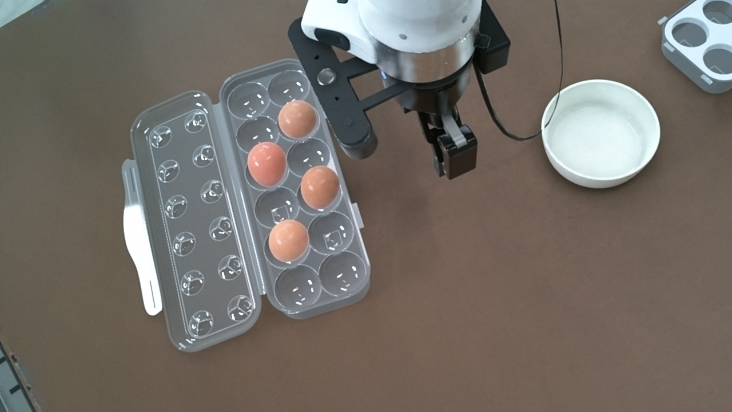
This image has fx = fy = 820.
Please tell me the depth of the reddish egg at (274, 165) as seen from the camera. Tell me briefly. Roughly 86.1 centimeters.
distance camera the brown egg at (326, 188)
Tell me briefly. Close to 84.0 centimeters.
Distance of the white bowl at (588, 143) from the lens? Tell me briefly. The white bowl at (588, 143) sits about 87.8 centimeters away.
